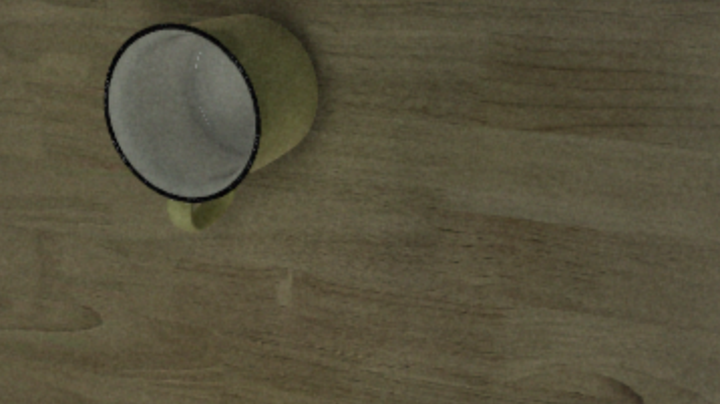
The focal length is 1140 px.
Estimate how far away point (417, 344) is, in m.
0.695
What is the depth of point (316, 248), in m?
0.701
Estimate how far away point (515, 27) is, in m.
0.606
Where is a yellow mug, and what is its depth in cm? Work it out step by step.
Position in the image: (157, 95)
Edges: (129, 170), (281, 26)
Span in the image = √((281 − 129)² + (170 − 26)²) = 209 px
Actual span ≈ 11.7 cm
Distance from the camera = focal length × actual span ÷ span in the image = 1140 × 11.7 ÷ 209 = 63.8 cm
